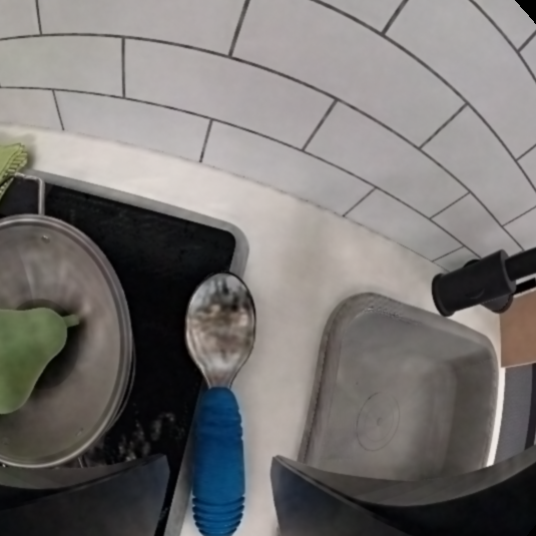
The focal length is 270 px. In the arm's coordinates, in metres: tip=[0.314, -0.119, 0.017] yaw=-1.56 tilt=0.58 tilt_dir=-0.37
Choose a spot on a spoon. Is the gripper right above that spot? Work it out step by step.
Spoon: pixel (225, 308)
Where the gripper would land: (214, 457)
Gap right in the picture ≈ 0.007 m
Gap up in the picture ≈ 0.063 m
Picture right, in the arm's axes = (cos(yaw), sin(yaw)) = (cos(-1.56), sin(-1.56)) = (0.011, -1.000)
Picture up, in the arm's axes = (-sin(yaw), cos(yaw)) = (1.000, 0.011)
Move = gap right × picture right + gap up × picture up = 0.007 × (0.011, -1.000) + 0.063 × (1.000, 0.011) = (0.063, -0.006) m
Goal = tip + move = (0.314, -0.119) + (0.063, -0.006) = (0.377, -0.125) m
Distance to move = √(0.063² + (-0.006)²) = 0.063 m
Lined up (within 0.02 m)? 0.063 ≥ 0.02, so no
